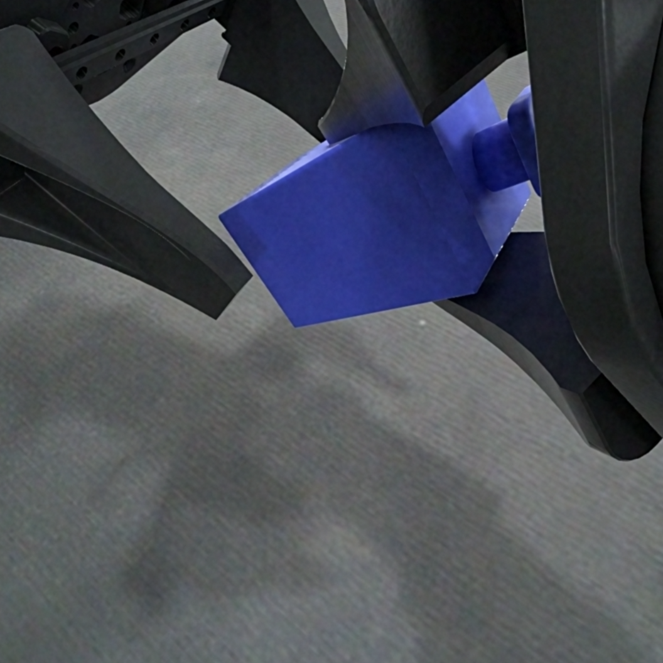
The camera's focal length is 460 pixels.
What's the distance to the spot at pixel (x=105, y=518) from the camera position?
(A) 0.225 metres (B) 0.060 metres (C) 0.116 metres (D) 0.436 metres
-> (A)
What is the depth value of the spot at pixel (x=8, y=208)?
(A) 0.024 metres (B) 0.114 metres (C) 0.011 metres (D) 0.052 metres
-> (B)
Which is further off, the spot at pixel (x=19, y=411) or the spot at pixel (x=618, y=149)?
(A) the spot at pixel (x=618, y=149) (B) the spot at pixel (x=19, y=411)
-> (B)
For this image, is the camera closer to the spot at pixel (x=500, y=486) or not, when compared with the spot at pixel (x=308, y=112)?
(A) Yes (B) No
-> (B)
